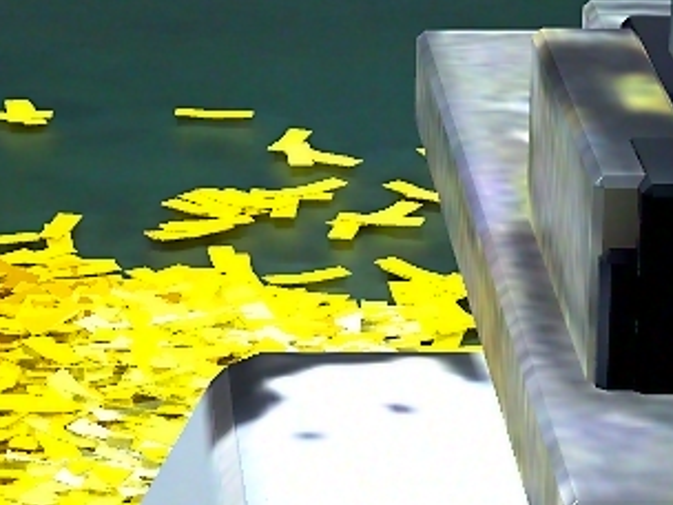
- estimated depth of the point at <660, 209>: 31.4 centimetres
- estimated depth of the point at <328, 96>: 85.0 centimetres
- estimated depth of the point at <381, 450>: 51.2 centimetres
- estimated depth of the point at <140, 433>: 65.4 centimetres
- estimated depth of the point at <629, 156>: 32.1 centimetres
- estimated depth of the point at <592, 12>: 41.4 centimetres
- the point at <629, 156> → the point at <381, 450> length: 19.4 centimetres
